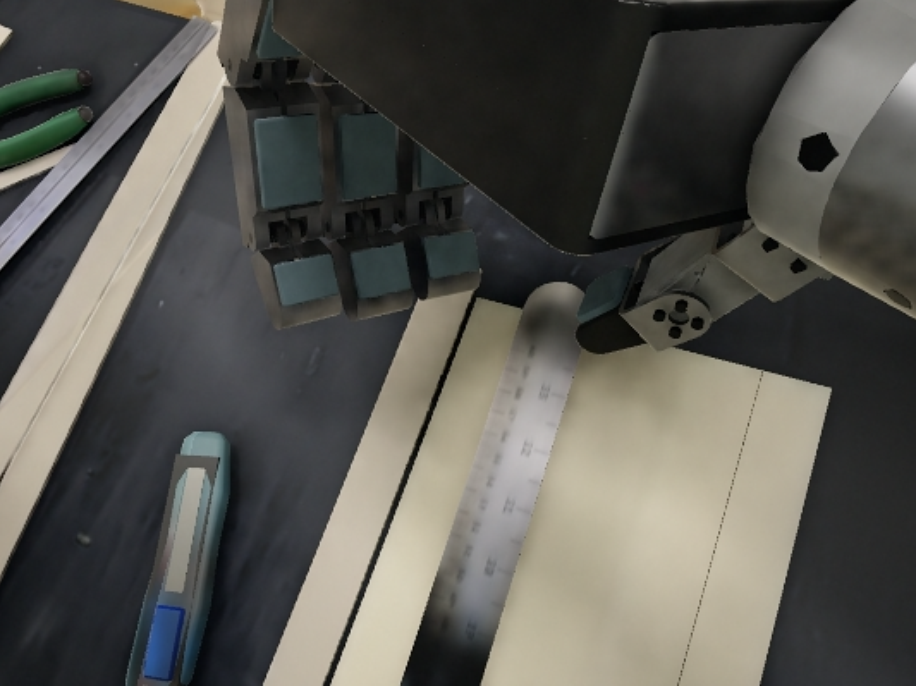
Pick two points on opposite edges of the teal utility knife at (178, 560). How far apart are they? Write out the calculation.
Real size: about 2.8 cm
Edges: (156, 555), (216, 569)
Size in pixels = sqrt((216 - 156)^2 + (569 - 555)^2) = 62 px
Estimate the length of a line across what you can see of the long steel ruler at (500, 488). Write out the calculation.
Real size: about 2.9 cm
Edges: (467, 478), (535, 500)
Size in pixels = sqrt((535 - 467)^2 + (500 - 478)^2) = 71 px
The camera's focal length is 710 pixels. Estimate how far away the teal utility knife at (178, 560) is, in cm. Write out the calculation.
Depth = focal length * real size / size in pixels = 710 * 2.8 / 62 = 32.1 cm
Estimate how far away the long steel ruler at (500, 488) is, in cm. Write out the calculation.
Depth = focal length * real size / size in pixels = 710 * 2.9 / 71 = 29.0 cm
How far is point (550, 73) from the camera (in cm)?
9.4
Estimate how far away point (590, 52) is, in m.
0.087
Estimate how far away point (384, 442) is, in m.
0.317
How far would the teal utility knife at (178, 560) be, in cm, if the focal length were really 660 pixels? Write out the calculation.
Depth = focal length * real size / size in pixels = 660 * 2.8 / 62 = 29.8 cm
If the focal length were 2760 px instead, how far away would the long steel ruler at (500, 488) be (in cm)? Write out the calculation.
Depth = focal length * real size / size in pixels = 2760 * 2.9 / 71 = 112.7 cm
